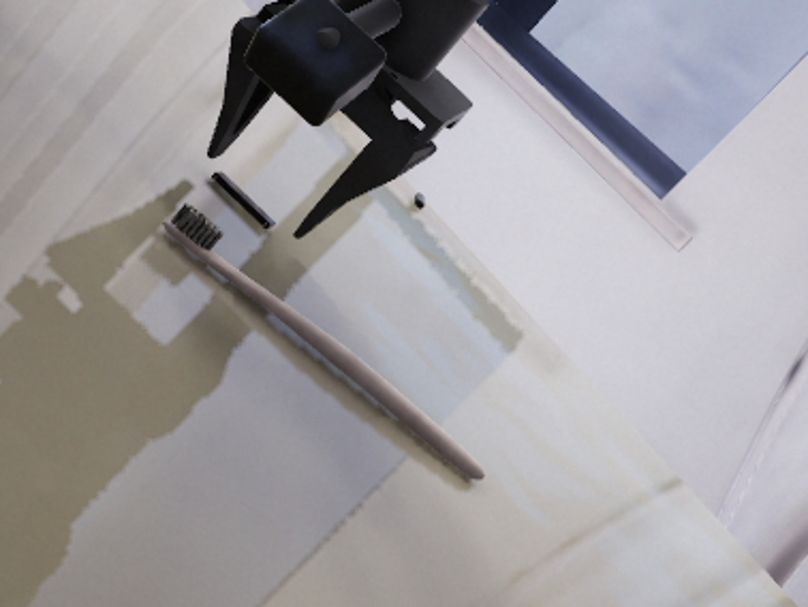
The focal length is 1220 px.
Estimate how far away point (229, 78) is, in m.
0.575
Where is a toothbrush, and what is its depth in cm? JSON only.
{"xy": [180, 225], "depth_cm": 49.2}
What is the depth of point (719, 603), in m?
0.715
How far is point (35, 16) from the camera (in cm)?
61.2
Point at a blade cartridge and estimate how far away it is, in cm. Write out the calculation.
Pixel: (263, 216)
Endpoints: (215, 173), (271, 226)
Size in the image = √((271 − 215)² + (226 − 173)²) = 77 px
Actual size ≈ 3.9 cm
Distance = focal length × actual size / size in the image = 1220 × 3.9 / 77 = 61.8 cm
